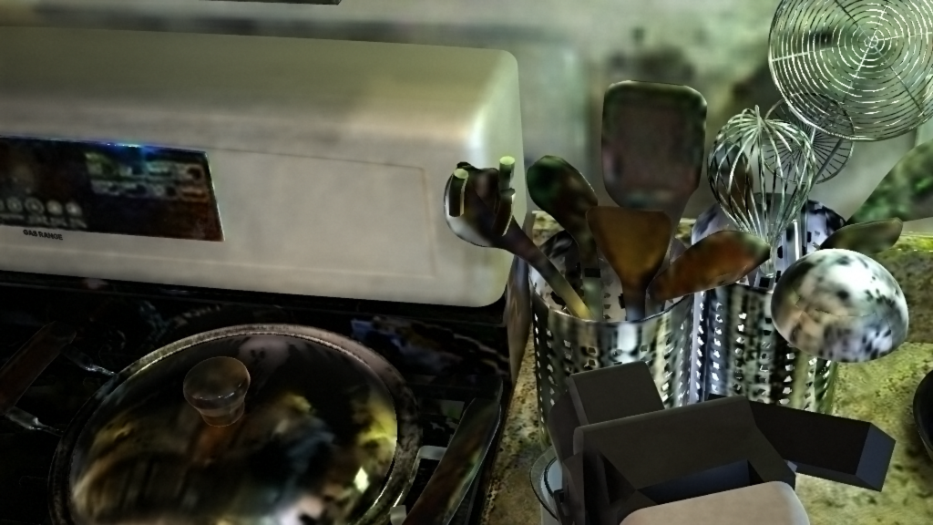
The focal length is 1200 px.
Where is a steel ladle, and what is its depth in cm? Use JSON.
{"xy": [841, 292], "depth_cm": 74.3}
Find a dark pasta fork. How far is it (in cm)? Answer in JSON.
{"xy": [483, 194], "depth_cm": 81.3}
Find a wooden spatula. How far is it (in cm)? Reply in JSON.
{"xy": [631, 242], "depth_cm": 85.1}
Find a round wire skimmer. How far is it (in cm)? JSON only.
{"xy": [902, 132], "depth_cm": 86.1}
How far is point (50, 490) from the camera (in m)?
0.856
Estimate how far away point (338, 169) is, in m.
0.897
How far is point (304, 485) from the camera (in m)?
0.814
